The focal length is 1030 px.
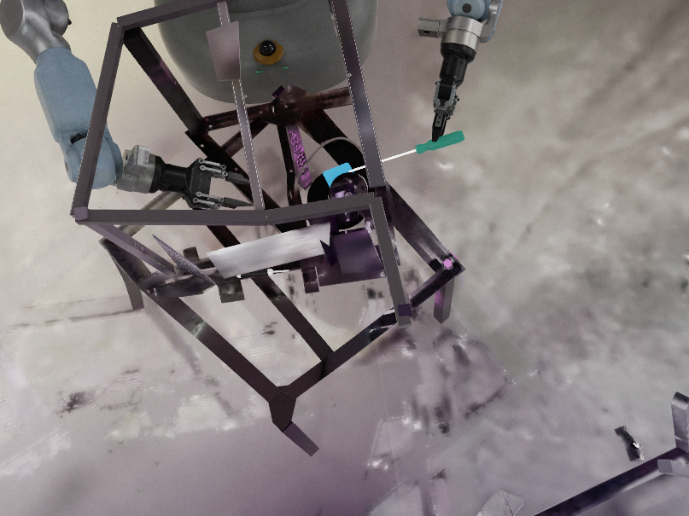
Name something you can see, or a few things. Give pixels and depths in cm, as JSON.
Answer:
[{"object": "green handled screwdriver", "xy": [441, 142], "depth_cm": 198.9}]

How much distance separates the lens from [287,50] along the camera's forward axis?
8.163ft

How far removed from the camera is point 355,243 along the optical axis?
5.979ft

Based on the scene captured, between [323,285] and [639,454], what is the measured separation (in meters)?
0.912

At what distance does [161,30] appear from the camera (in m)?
2.565

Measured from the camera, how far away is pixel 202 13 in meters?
2.525

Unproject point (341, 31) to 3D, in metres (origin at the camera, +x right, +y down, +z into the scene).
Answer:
(-0.004, -0.354, 1.613)

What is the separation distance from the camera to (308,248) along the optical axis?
1875 millimetres

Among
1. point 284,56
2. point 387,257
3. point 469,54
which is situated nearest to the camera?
point 387,257

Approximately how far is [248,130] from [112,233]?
0.287 metres

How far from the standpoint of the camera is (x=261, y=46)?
2.476 m

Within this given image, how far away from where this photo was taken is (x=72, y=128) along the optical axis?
1.866 metres

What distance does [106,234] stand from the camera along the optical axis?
65.81 inches

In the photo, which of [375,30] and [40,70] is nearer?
[40,70]

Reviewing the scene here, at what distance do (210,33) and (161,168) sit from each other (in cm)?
33.1

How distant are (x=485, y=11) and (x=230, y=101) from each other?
0.871 meters

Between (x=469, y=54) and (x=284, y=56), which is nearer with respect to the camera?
(x=469, y=54)

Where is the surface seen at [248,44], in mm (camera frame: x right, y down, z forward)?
(-234, -517, 2494)
